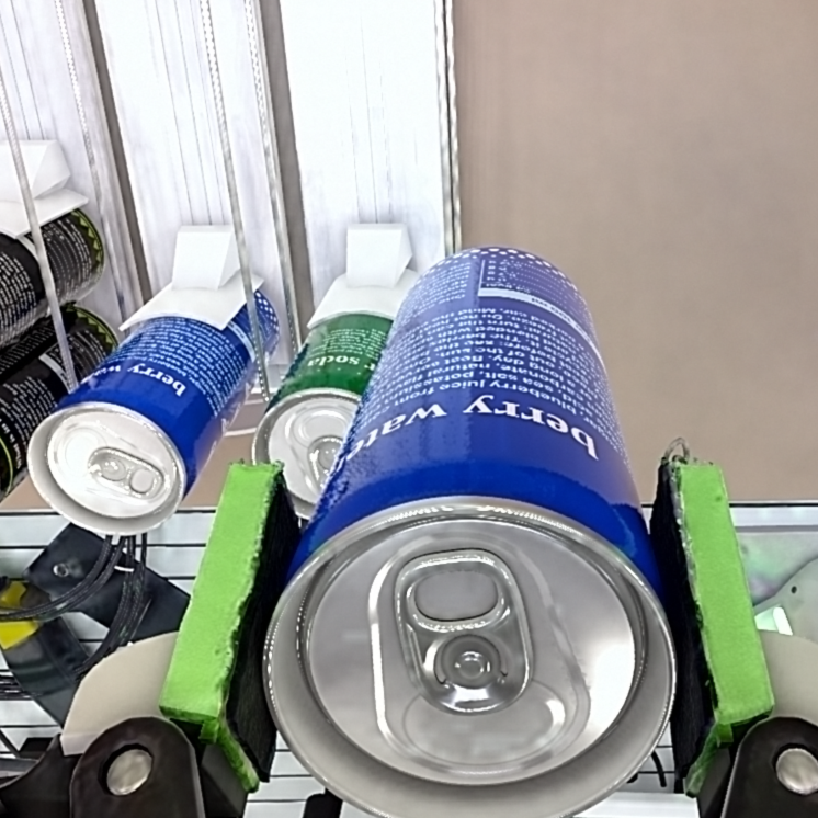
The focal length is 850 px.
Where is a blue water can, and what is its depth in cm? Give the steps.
Location: (410, 658)
Edge pixels: (325, 480), (669, 627)
Apparent size = √((669 − 325)² + (627 − 480)²) = 374 px
Real size ≈ 4.9 cm
Depth = focal length × real size / apparent size = 850 × 4.9 / 374 = 11.1 cm
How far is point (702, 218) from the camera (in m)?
0.39
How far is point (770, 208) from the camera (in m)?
0.39
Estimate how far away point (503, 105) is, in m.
0.37
